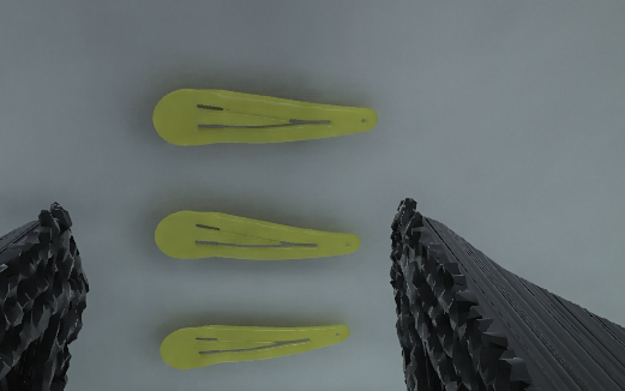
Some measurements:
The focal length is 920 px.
* **the yellow hair clip at x=259, y=109 depth:** 0.18 m
* **the spot at x=179, y=326 distance from the spot at x=170, y=18:** 0.08 m
* **viewer distance to the spot at x=611, y=61:** 0.18 m
* **spatial distance the spot at x=498, y=239 to the yellow hair clip at x=259, y=109:** 0.06 m
* **the spot at x=498, y=239 distance to camera:** 0.21 m
* **the spot at x=46, y=173 distance from the spot at x=190, y=176:** 0.03 m
